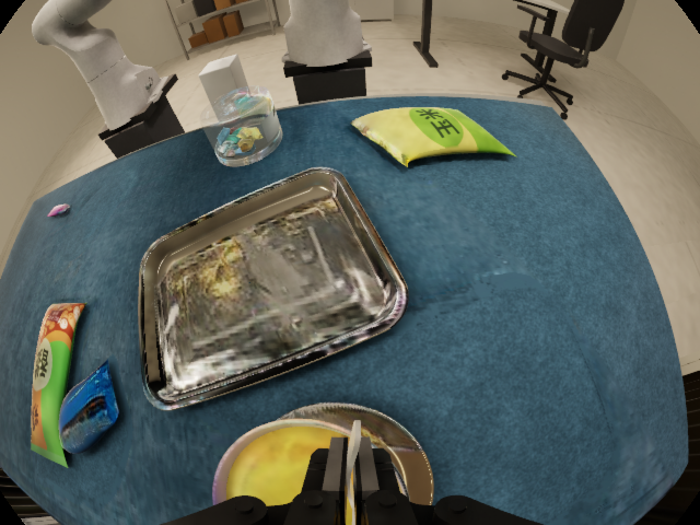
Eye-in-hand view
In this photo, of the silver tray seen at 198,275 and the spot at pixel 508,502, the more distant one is the silver tray seen at 198,275.
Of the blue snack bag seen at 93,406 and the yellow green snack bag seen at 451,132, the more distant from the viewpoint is the yellow green snack bag.
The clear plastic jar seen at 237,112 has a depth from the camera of 0.300 metres.
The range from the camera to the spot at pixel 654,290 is 0.214 metres.
